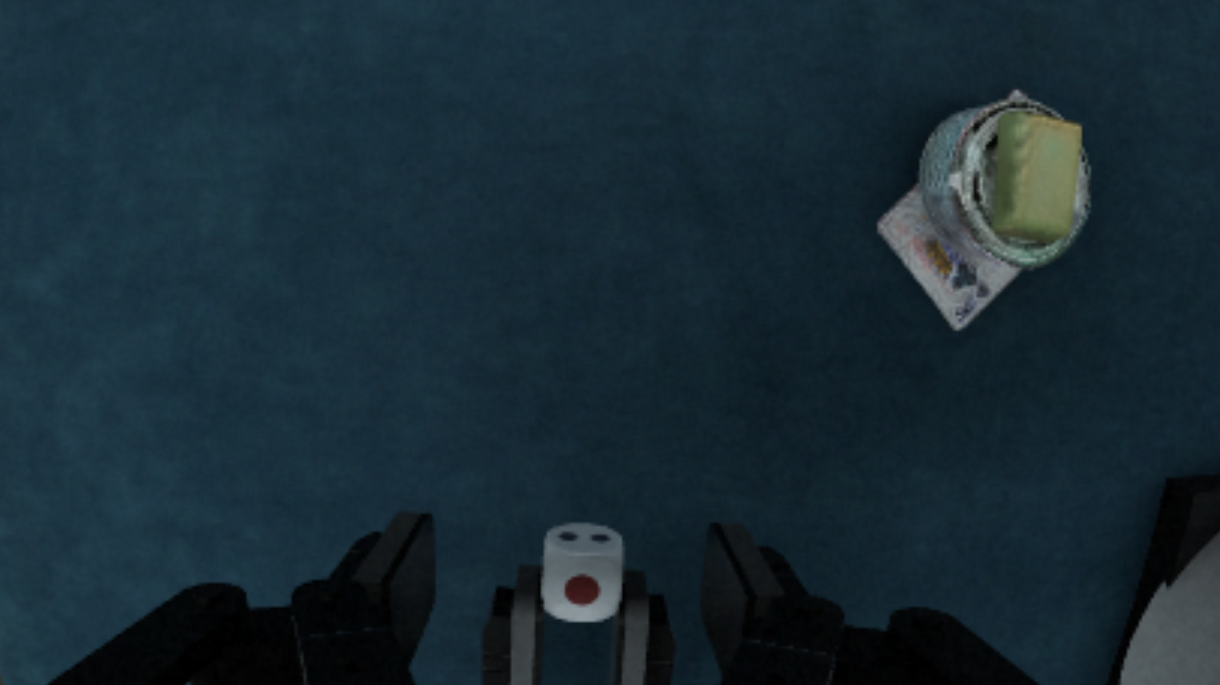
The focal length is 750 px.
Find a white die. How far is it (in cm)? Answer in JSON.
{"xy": [578, 575], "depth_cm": 15.7}
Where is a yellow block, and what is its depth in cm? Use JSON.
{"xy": [1044, 142], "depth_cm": 20.5}
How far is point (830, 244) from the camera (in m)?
0.27
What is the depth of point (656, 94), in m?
0.25
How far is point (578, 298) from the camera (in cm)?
27.1
